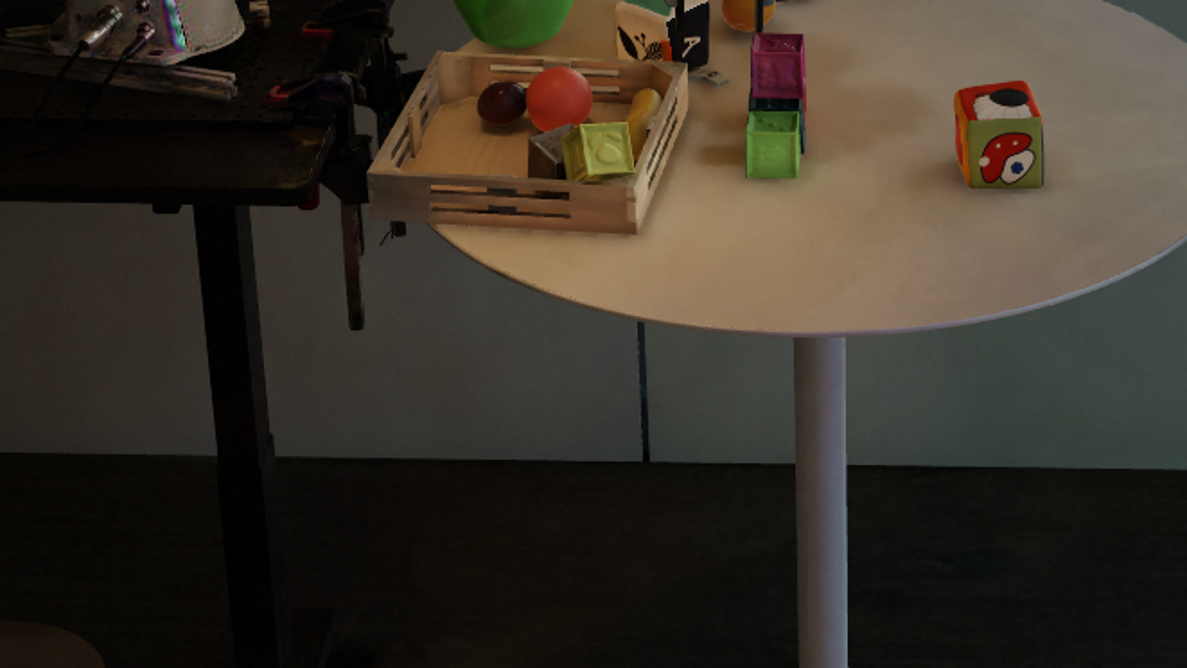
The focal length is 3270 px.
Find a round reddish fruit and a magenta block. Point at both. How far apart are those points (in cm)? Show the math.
Round reddish fruit: pixel (552, 90), depth: about 347.9 cm
Magenta block: pixel (778, 61), depth: about 345.0 cm
Offset across the image: about 24.2 cm
Depth offset = 347.9 - 345.0 = 2.9 cm
Straight-line distance = sqrt(offset across the image^2 + depth offset^2) = sqrt(24.2^2 + 2.9^2) = 24.4 cm
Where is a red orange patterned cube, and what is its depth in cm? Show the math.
Position in the image: (1001, 135)
Edge pixels: (998, 82), (998, 188)
Size in pixels = 188 - 82 = 106 px
Physical size: about 11.2 cm
Distance from the camera = focal length * physical size / size in pixels = 3270 * 11.2 / 106 = 345.5 cm
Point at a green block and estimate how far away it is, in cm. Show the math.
Position in the image: (764, 139)
Edge pixels: (773, 111), (773, 177)
Size in pixels = 177 - 111 = 66 px
Physical size: about 7.2 cm
Distance from the camera = focal length * physical size / size in pixels = 3270 * 7.2 / 66 = 356.7 cm
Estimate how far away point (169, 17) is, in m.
3.689
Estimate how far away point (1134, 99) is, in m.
3.566
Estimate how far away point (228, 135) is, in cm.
363.1
